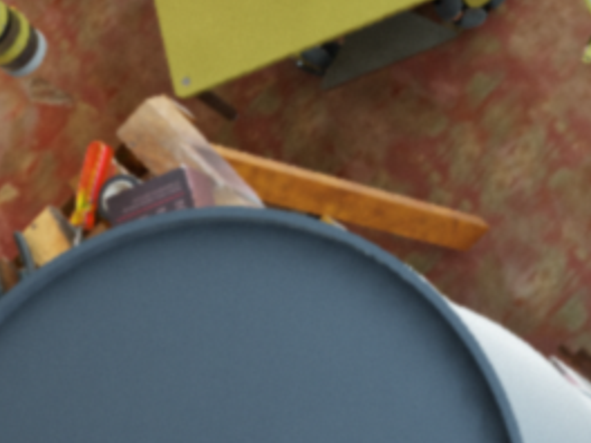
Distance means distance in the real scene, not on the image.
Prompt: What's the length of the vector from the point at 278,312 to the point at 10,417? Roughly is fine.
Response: 0.3 m

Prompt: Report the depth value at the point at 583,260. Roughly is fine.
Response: 3.8 m

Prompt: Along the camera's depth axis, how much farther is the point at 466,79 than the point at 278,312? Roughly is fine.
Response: 1.5 m

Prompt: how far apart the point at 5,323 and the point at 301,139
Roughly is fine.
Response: 1.5 m

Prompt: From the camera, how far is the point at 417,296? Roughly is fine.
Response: 2.4 m

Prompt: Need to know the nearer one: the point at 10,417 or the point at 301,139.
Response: the point at 10,417

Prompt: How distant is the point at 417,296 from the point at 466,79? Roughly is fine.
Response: 1.6 m

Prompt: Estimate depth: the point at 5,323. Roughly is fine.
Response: 2.6 m

